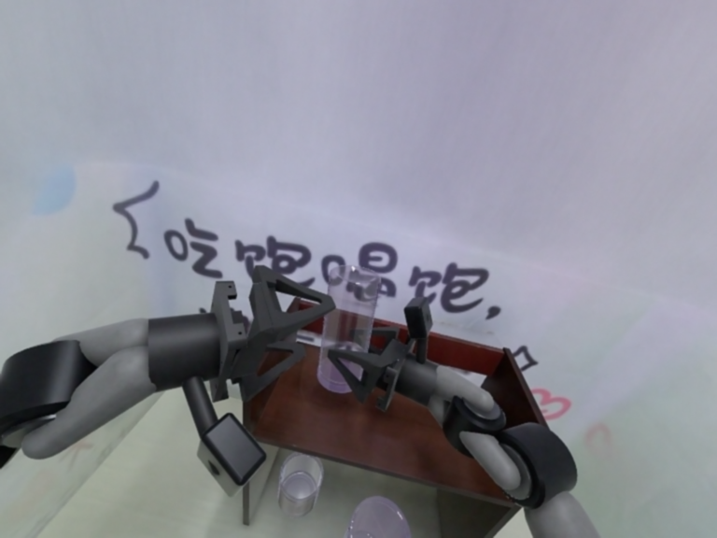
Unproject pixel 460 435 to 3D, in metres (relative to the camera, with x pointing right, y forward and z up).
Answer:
(0.112, 0.300, -0.183)

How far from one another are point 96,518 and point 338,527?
421 millimetres

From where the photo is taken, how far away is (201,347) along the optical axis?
208mm

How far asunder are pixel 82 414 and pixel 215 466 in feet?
0.297

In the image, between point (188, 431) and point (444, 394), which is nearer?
point (444, 394)

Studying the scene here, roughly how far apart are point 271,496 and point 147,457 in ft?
0.881

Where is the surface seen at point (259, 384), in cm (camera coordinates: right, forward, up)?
(-10.1, 27.7, -11.7)

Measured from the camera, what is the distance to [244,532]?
491mm

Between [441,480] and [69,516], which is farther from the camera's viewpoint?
[69,516]

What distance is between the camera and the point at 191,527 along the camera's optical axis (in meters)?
0.484

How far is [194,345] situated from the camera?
20.6 centimetres

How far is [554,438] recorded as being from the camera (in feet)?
0.915

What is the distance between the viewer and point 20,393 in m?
0.169

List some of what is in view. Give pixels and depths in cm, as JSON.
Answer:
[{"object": "tall slim clear container", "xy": [341, 322], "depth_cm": 36.3}, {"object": "short clear plastic jar", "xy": [299, 479], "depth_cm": 50.6}]

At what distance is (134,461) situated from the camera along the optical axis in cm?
54.9

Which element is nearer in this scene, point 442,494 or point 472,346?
point 472,346

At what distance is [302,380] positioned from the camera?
463 mm

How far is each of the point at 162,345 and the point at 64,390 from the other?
6.0 cm
